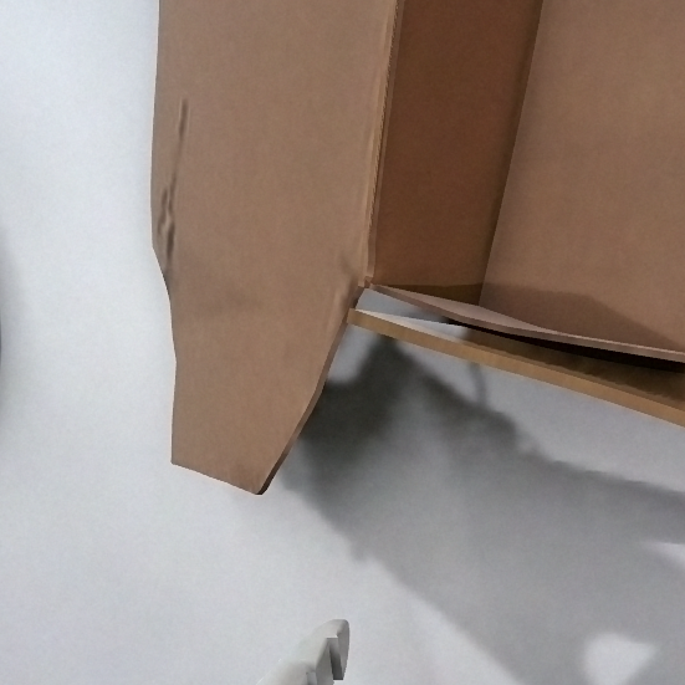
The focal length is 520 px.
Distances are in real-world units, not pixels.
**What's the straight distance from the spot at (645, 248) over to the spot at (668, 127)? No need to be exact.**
Close to 3 cm.

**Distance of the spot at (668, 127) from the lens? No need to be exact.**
The spot at (668, 127) sits about 13 cm away.

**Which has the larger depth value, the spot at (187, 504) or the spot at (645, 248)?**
The spot at (187, 504) is further away.

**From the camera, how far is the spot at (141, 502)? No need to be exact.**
That's 25 cm.

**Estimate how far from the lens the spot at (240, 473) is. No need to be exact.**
Approximately 15 cm.

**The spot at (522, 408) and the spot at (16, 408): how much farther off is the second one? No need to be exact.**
14 cm more distance.

